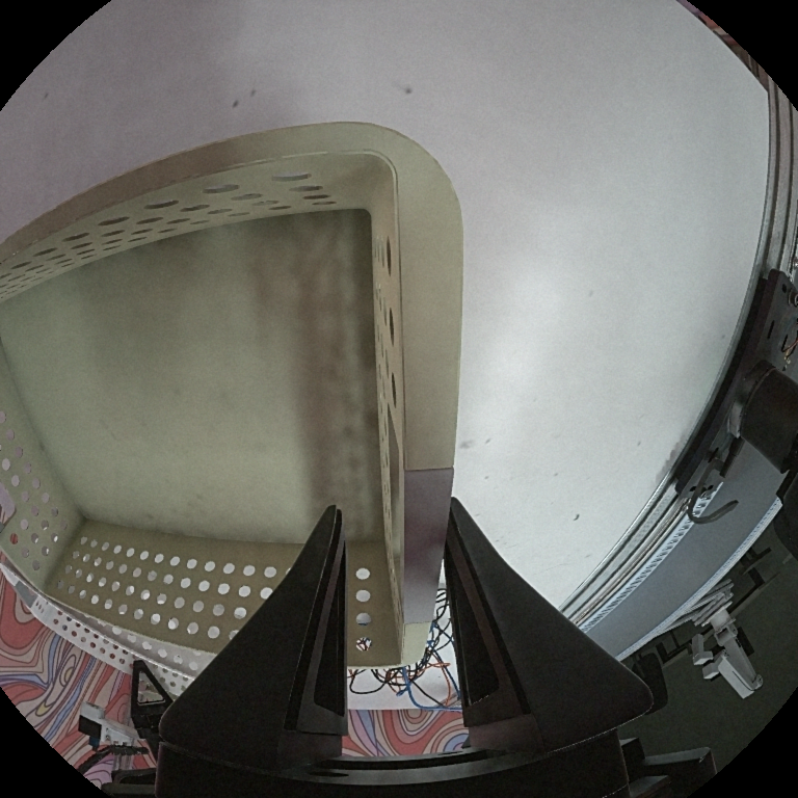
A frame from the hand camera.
hand lined up w/ the surface at <498, 449> to within 0.037 metres? (Y/N) -> N.
gripper pushed 0.03 metres where it points... still short of the green basket at <322, 400>? (Y/N) -> Y.
How far from the tips of my gripper is the surface at <167, 142> (m)? Just the number. -> 0.175
left/right distance from the fingertips to the green basket at <322, 400>
I need it in m. -> 0.029 to the left
Say whether the surface at <61, 376> is less than 0.09 metres from the pincer tips. (Y/N) -> N.
